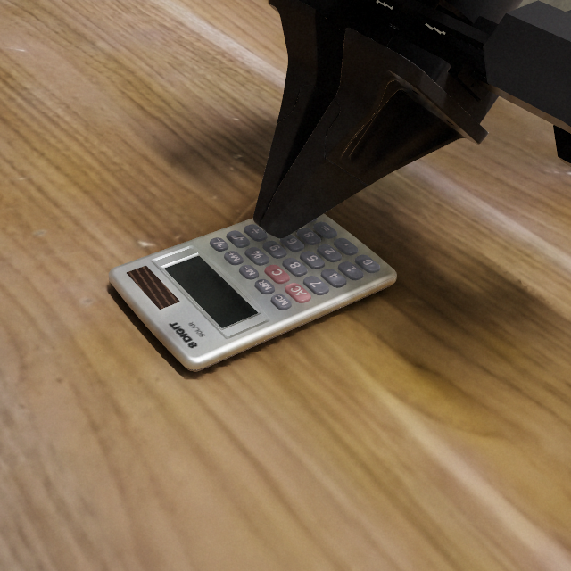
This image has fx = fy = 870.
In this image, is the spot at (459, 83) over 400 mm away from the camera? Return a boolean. false
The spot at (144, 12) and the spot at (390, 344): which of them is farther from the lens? the spot at (144, 12)
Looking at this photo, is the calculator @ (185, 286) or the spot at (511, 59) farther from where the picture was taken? the calculator @ (185, 286)
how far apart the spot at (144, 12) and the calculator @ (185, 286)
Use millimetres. 260 mm
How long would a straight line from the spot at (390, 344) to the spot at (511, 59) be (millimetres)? 101 mm
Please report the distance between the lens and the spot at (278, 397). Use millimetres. 265 mm
